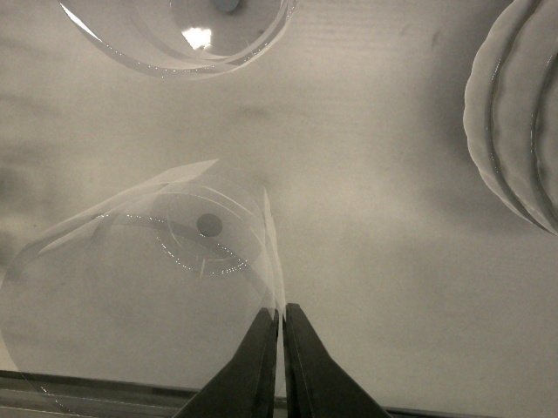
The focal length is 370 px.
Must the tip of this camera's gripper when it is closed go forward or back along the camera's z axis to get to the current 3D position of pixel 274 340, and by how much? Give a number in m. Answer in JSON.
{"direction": "back", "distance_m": 0.023}

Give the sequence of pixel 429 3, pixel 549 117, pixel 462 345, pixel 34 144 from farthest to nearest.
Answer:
pixel 462 345 > pixel 34 144 > pixel 429 3 > pixel 549 117

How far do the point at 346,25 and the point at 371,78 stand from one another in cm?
3.0

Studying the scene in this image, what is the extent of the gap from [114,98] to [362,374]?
0.241m

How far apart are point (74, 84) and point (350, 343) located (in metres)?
0.236

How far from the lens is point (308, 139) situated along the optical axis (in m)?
0.210

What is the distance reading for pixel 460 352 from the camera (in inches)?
9.77

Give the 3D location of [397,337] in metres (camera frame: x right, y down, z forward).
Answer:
(0.080, 0.087, 0.247)

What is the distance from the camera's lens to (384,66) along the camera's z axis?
0.644 feet

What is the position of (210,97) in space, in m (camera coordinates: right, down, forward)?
(-0.038, -0.063, 0.206)

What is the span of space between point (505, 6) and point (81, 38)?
8.77 inches

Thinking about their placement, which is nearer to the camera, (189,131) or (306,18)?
(306,18)

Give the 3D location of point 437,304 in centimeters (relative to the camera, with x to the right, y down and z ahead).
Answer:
(10.3, 6.2, 23.8)

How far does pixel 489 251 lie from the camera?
0.225m

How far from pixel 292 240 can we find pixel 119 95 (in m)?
0.132

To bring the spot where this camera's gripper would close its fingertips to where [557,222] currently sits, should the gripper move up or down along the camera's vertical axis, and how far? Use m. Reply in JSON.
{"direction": "up", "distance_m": 0.023}

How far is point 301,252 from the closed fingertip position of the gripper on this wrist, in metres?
0.122

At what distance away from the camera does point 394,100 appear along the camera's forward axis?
20.1 centimetres

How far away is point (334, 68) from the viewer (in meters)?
0.198

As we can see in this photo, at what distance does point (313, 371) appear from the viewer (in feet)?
0.227

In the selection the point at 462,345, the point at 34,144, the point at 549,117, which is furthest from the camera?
the point at 462,345

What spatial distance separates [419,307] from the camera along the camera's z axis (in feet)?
0.786

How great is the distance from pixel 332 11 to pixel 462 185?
0.397ft

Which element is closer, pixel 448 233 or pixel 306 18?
pixel 306 18

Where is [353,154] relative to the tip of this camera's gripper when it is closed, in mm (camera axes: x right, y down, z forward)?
(43, -59, 101)

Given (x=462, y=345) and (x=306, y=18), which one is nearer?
(x=306, y=18)

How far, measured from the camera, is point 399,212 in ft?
0.723
